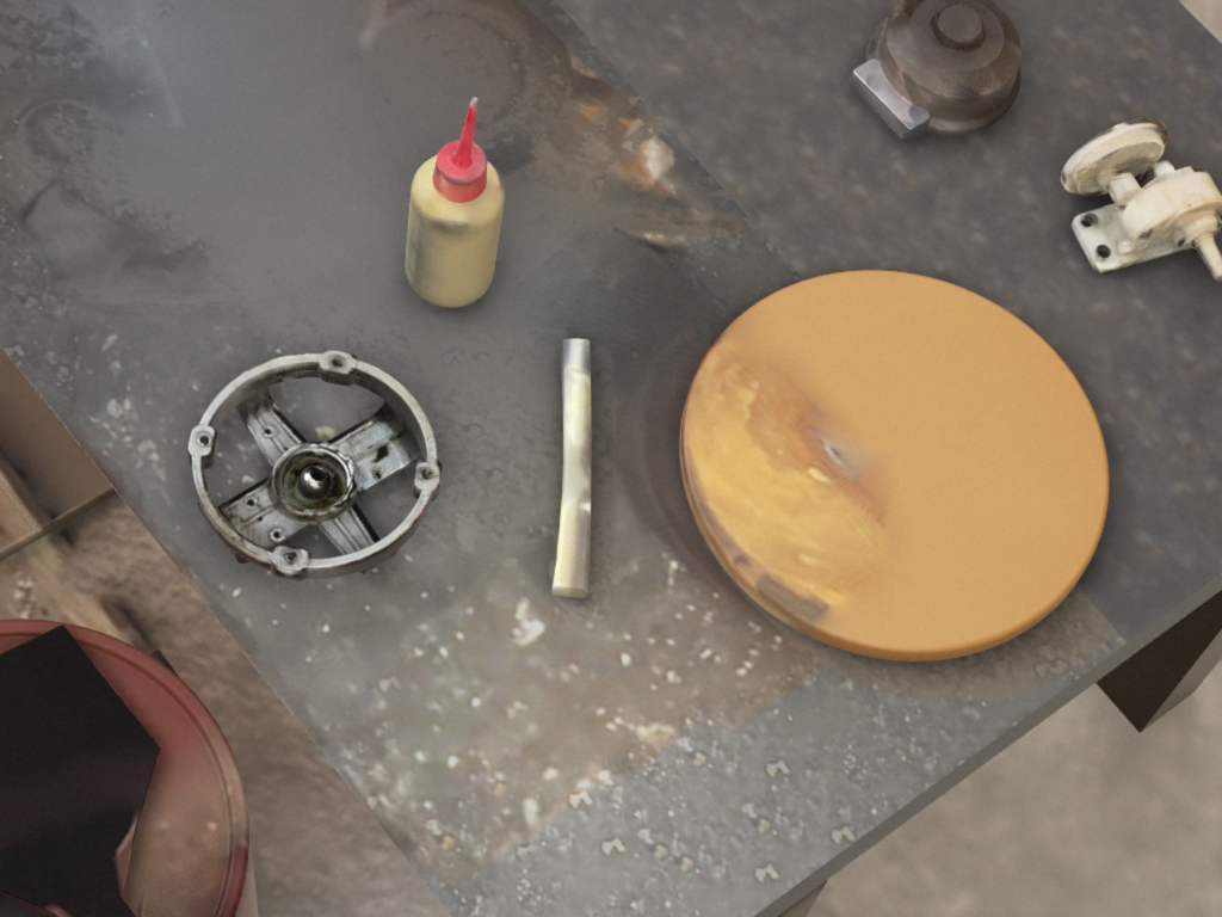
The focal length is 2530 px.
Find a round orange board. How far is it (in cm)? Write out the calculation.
Location: (845, 457)
Endpoints: (698, 367), (1089, 563)
Apparent size = √((1089 − 698)² + (563 − 367)²) = 437 px
Real size ≈ 20.1 cm
Depth = focal length × real size / apparent size = 2530 × 20.1 / 437 = 116.4 cm
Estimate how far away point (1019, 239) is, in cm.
125.1
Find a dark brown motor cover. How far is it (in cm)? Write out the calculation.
Location: (915, 92)
Endpoints: (853, 71), (1020, 71)
Apparent size = 1020 − 853 = 167 px
Real size ≈ 8.3 cm
Depth = focal length × real size / apparent size = 2530 × 8.3 / 167 = 125.7 cm
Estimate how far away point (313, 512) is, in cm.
112.0
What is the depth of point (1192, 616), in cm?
151.8
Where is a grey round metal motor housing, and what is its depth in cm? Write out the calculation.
Location: (244, 530)
Endpoints: (195, 491), (435, 442)
Apparent size = √((435 − 195)² + (491 − 442)²) = 245 px
Real size ≈ 10.7 cm
Depth = focal length × real size / apparent size = 2530 × 10.7 / 245 = 110.5 cm
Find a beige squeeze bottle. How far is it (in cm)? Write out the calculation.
Location: (449, 251)
Endpoints: (408, 227), (498, 238)
Apparent size = √((498 − 408)² + (238 − 227)²) = 91 px
Real size ≈ 4.1 cm
Depth = focal length × real size / apparent size = 2530 × 4.1 / 91 = 114.0 cm
